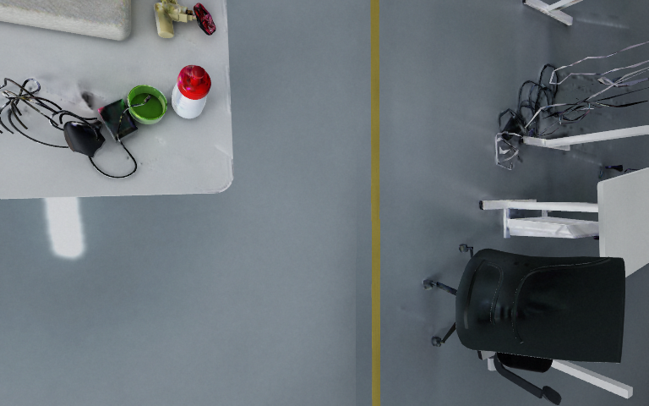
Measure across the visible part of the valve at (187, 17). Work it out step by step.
Physical span ≈ 9.9 cm
Edges: (155, 19), (211, 16)
Span in the image = sqrt((211 - 155)^2 + (19 - 16)^2) = 56 px
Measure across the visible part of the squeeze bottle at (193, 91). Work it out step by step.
Physical span ≈ 5.3 cm
Edges: (175, 86), (206, 96)
Span in the image = sqrt((206 - 175)^2 + (96 - 86)^2) = 33 px
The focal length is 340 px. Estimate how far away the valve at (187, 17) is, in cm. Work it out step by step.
Distance = focal length * physical span / span in the image = 340 * 9.9 / 56 = 60.1 cm
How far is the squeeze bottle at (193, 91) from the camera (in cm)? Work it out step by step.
Distance = focal length * physical span / span in the image = 340 * 5.3 / 33 = 54.6 cm
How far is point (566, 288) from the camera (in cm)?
102.8
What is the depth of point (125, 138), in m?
0.589
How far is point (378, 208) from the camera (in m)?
1.784
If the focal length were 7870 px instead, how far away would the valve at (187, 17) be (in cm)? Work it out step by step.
Distance = focal length * physical span / span in the image = 7870 * 9.9 / 56 = 1391.3 cm
